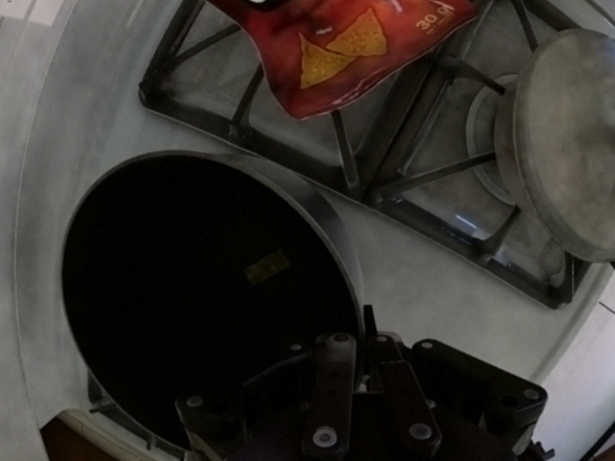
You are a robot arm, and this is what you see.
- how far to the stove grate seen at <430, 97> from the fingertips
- Around 17.9 centimetres
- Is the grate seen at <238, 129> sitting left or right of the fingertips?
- Left
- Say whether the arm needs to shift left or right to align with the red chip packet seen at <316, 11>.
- Left
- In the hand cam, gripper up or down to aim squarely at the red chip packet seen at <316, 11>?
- Up
